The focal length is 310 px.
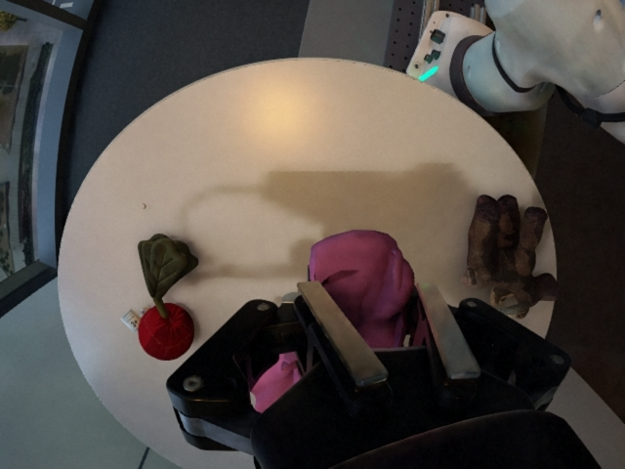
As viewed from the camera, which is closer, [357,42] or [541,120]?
[357,42]

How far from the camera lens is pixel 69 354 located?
96.7 cm

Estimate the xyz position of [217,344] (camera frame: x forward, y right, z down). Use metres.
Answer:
(0.091, -0.031, 0.035)

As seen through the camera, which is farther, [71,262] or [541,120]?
[541,120]

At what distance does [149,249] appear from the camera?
1.106 ft

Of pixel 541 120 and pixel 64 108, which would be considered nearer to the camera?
pixel 541 120

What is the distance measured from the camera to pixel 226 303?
397mm

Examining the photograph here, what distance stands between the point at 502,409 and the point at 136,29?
6.084ft

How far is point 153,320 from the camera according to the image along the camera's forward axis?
13.60 inches

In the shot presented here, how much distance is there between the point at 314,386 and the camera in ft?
0.258

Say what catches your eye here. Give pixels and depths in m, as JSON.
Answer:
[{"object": "brown plush toy", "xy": [513, 271], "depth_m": 0.343}]

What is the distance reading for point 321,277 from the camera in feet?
0.471

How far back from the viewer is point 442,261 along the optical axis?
391 millimetres

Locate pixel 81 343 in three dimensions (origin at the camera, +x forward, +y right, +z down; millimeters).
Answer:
(419, -420, 198)

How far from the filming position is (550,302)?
0.427 m

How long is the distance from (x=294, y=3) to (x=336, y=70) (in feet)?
4.166

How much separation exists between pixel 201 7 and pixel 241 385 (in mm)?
1684

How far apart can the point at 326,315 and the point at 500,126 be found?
2.038ft
